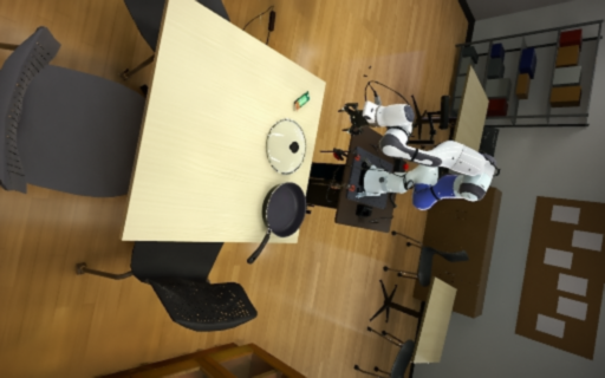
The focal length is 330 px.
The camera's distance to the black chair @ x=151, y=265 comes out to 5.0 ft.
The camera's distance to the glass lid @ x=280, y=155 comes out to 5.2 ft.
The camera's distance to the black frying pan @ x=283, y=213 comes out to 5.6 ft.
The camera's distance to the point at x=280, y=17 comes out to 8.1 ft.
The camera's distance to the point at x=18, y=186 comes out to 2.9 ft.
